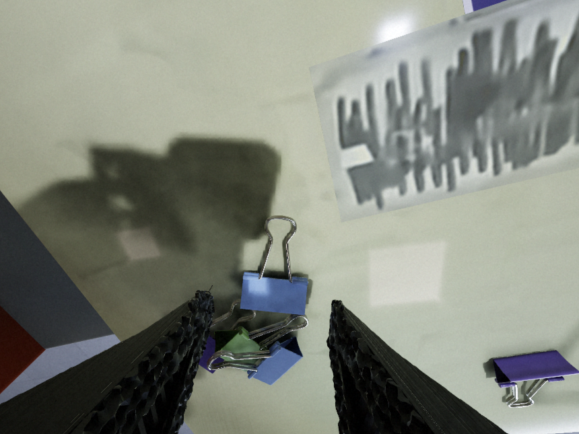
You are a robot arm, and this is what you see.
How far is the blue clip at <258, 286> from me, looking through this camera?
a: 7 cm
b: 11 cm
b: 11 cm
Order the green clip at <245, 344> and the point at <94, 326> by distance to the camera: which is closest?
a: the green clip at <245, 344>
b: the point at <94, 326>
a: the green clip at <245, 344>
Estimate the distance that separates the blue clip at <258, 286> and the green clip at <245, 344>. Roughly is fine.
4 cm
